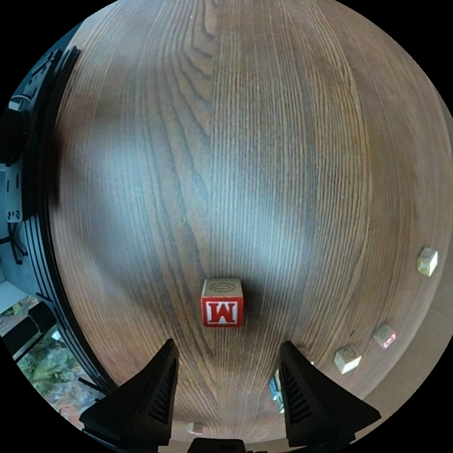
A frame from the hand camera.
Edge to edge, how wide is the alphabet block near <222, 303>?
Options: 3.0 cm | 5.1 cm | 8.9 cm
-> 3.0 cm
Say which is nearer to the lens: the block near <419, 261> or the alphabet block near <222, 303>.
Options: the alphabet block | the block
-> the alphabet block
